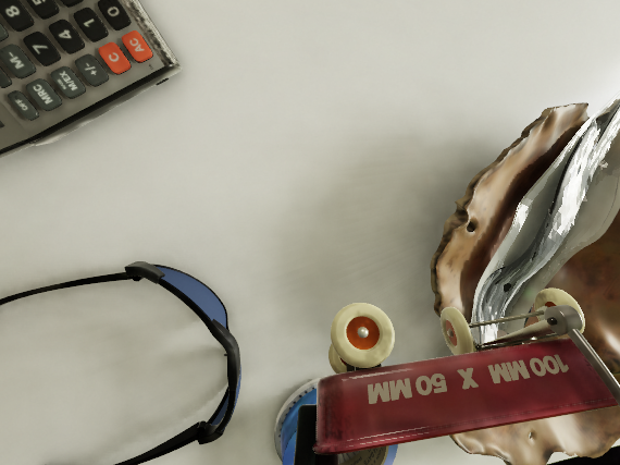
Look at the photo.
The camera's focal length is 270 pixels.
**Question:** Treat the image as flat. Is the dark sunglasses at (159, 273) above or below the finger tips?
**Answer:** The dark sunglasses at (159, 273) appears above the finger tips in the image.

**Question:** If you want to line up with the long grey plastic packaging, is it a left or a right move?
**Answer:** That's right.

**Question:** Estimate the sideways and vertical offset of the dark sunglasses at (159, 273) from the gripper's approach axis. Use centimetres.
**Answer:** Move 9.4 centimeters to the left and 2.6 centimeters up.

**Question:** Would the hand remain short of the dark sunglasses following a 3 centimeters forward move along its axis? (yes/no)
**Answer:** Yes.

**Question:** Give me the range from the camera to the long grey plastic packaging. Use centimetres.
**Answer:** The depth is 19.0 centimeters.

